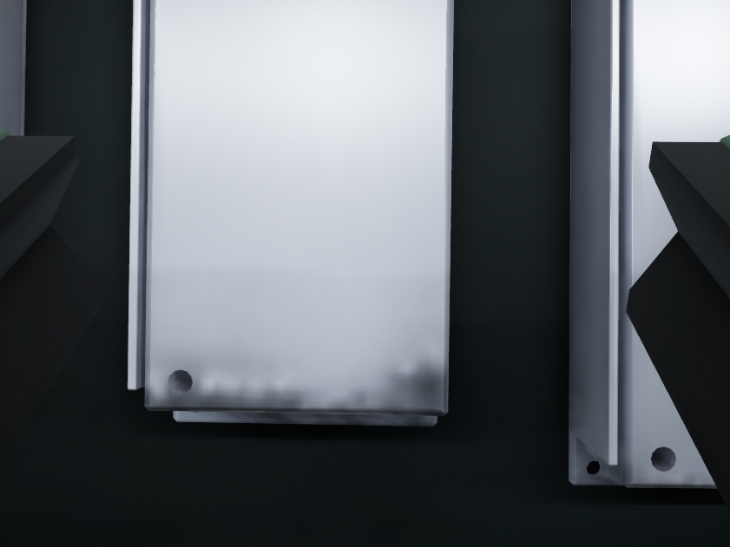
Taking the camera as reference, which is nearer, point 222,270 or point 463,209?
point 222,270

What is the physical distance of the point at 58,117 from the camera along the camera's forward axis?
0.17 m

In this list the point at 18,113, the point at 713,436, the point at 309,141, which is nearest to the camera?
the point at 713,436

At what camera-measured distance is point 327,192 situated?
5.54 inches

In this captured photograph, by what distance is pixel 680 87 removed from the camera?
13.9 centimetres

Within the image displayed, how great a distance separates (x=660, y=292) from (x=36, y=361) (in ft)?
0.22

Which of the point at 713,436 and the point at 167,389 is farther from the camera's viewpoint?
the point at 167,389

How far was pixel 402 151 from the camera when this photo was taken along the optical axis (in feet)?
0.46

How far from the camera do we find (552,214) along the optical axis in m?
0.17

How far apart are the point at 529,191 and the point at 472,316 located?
0.092 feet

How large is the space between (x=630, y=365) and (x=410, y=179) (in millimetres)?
48

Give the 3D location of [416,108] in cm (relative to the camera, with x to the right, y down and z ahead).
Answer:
(0.8, -2.7, 14.0)

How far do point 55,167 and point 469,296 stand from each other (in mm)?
100

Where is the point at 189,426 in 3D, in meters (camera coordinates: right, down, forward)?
(-0.036, 0.031, 0.174)

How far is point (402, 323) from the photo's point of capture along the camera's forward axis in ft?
0.46

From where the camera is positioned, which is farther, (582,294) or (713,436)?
(582,294)

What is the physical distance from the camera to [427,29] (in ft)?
0.46

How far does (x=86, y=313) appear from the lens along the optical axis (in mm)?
98

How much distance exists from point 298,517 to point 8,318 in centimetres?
10.2

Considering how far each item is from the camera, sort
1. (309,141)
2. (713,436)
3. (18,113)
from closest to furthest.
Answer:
(713,436)
(309,141)
(18,113)

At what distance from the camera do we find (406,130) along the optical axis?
14.0cm

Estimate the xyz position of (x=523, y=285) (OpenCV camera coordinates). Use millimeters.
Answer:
(32, 2, 172)

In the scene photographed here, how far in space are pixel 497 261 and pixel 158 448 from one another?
0.08m
